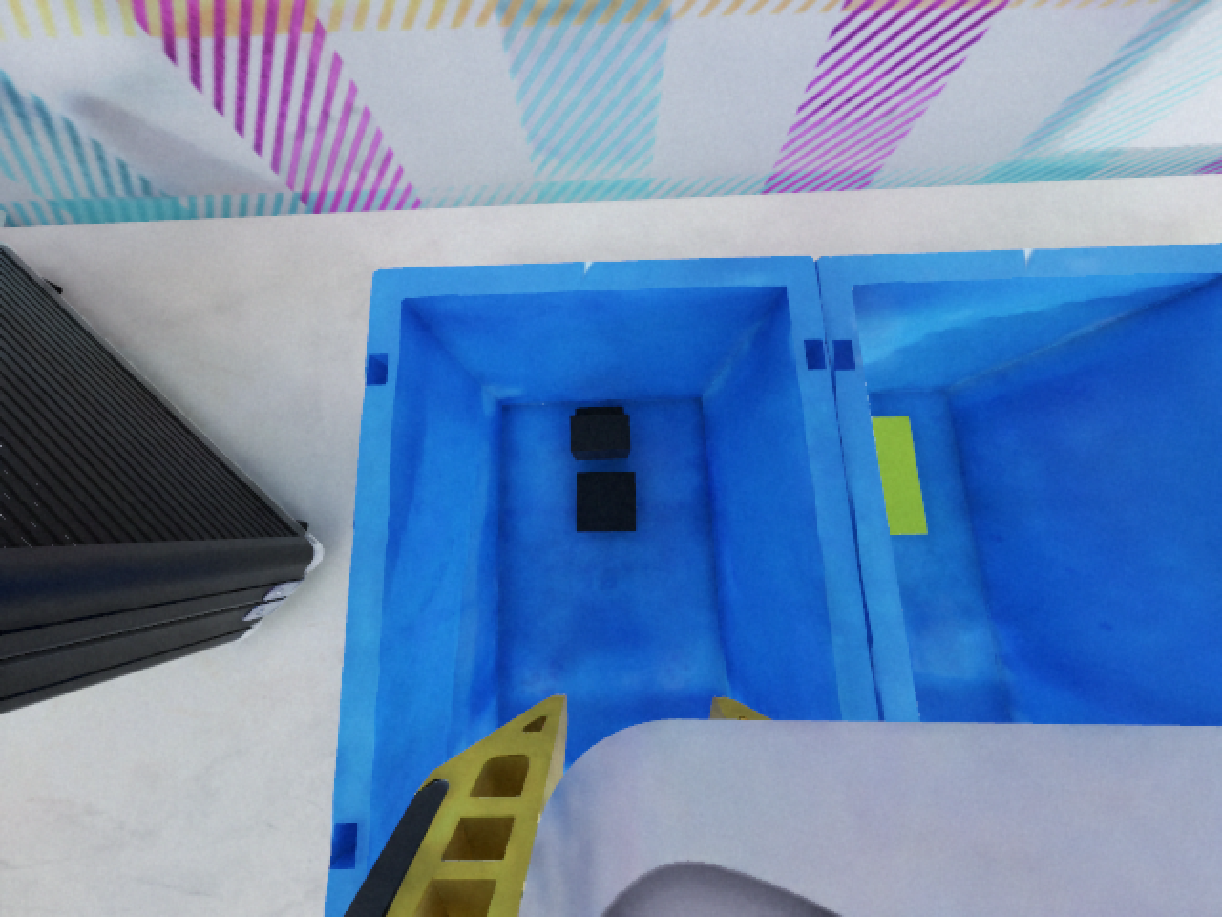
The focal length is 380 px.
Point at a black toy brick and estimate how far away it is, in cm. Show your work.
Position in the image: (604, 436)
Edges: (571, 433), (629, 433)
Apparent size = 629 - 571 = 58 px
Real size ≈ 3.1 cm
Distance = focal length · real size / apparent size = 380 · 3.1 / 58 = 20.3 cm
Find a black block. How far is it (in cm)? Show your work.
Position in the image: (613, 511)
Edges: (576, 502), (635, 502)
Apparent size = 635 - 576 = 59 px
Real size ≈ 3.1 cm
Distance = focal length · real size / apparent size = 380 · 3.1 / 59 = 20.0 cm
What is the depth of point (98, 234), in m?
0.256
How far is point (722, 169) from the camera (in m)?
0.277
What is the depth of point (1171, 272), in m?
0.130
